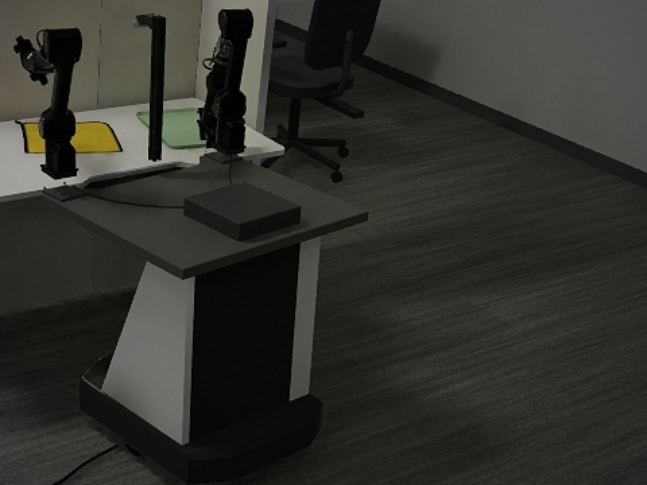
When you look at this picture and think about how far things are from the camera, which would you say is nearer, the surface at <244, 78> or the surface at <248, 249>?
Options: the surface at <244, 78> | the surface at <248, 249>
the surface at <248, 249>
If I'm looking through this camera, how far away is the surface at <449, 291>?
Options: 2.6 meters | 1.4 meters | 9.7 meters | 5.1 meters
5.1 meters
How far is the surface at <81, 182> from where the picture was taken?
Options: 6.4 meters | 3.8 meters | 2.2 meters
3.8 meters
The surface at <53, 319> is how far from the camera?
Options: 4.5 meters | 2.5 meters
4.5 meters
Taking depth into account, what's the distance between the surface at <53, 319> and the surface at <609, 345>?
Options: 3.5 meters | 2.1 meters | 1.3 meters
2.1 meters
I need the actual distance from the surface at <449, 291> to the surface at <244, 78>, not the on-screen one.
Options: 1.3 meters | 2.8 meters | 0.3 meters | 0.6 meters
1.3 meters
